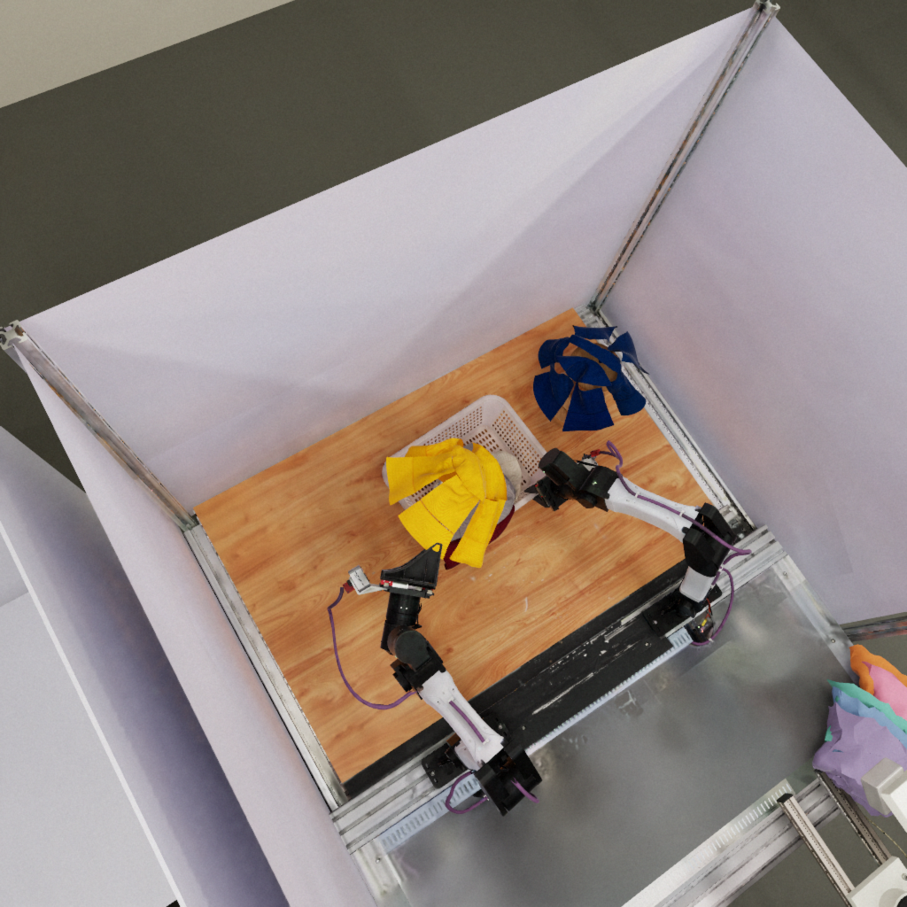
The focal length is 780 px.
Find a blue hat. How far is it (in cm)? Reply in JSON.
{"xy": [582, 411], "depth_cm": 183.6}
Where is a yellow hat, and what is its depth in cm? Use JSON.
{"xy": [406, 476], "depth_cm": 151.8}
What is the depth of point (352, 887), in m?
1.365
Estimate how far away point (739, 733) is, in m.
1.797
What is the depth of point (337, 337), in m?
1.465
